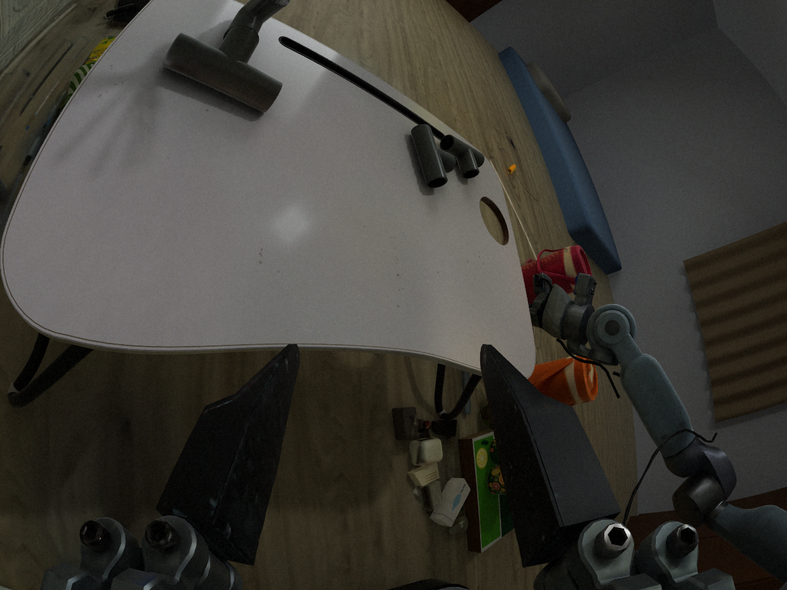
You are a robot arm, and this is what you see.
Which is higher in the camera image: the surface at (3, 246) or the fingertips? the surface at (3, 246)
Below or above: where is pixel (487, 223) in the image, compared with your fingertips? above
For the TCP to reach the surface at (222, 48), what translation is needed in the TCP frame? left by 140 mm / up by 139 mm / forward by 203 mm
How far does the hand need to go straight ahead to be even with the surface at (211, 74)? approximately 187 mm
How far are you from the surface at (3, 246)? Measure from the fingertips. approximately 219 mm
